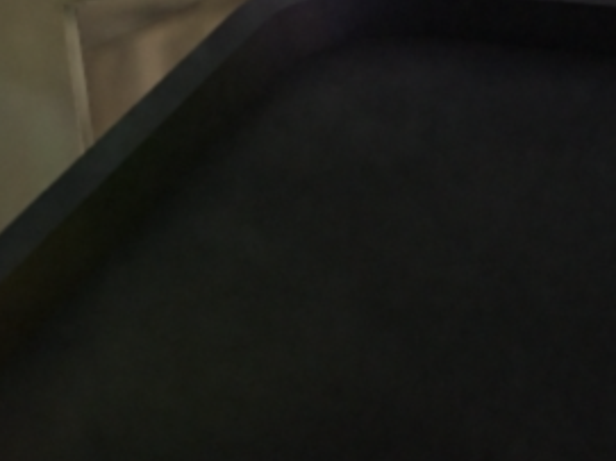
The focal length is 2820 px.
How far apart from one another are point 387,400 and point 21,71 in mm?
752

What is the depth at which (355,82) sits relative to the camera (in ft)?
2.734

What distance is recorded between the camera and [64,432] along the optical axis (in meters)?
0.652

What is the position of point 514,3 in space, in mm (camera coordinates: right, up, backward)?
(62, 68, -843)

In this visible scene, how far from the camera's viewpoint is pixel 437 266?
0.712m

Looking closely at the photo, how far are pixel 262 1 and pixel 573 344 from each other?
233 millimetres

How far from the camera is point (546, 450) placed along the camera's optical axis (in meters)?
0.620

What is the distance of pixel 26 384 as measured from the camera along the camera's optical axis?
0.677 metres

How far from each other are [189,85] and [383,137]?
0.058 metres

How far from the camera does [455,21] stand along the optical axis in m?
0.854

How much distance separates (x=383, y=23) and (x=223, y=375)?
0.221 metres

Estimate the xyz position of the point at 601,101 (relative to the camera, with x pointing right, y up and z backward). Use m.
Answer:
(0.083, 0.037, -0.800)

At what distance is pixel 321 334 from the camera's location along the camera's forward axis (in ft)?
2.244

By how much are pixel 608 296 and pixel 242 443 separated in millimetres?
105

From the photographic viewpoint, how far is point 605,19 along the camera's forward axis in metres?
0.828

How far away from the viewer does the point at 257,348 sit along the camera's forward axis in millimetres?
681

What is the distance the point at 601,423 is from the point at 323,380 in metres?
0.071

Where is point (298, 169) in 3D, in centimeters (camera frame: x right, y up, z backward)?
(-0.3, 1.7, -77.9)
